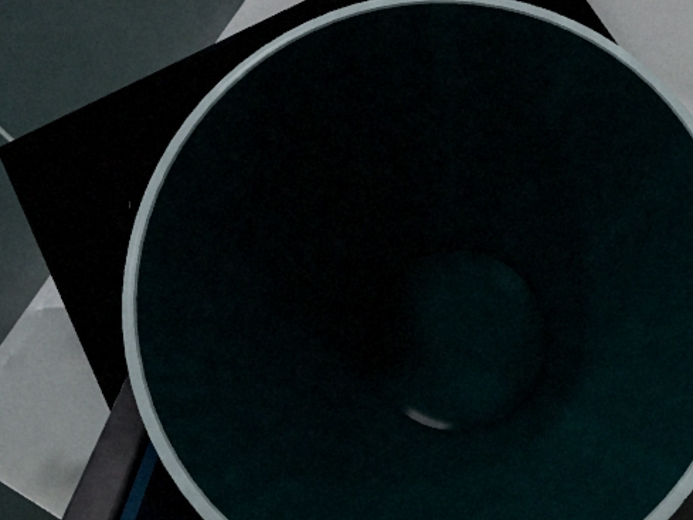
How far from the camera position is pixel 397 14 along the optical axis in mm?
95

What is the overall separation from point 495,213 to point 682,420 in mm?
94

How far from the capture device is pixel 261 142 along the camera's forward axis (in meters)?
0.11

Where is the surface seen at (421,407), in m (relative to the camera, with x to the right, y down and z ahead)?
(0.024, 0.045, 0.200)

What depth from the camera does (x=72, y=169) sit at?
28.5 cm

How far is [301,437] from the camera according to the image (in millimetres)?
127

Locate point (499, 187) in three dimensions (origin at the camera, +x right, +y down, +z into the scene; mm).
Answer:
(38, -18, 154)

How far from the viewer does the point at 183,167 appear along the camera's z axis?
9.7 centimetres

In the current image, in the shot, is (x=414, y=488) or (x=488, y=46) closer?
(x=488, y=46)

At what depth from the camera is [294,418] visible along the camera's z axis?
5.14 inches

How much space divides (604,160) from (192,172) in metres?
0.07

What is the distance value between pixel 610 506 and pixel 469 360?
11.5 cm

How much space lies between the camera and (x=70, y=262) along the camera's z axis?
10.35 inches

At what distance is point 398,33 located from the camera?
0.10 meters

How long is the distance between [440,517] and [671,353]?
49 millimetres

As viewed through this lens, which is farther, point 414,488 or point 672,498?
point 414,488

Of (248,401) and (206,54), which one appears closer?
(248,401)
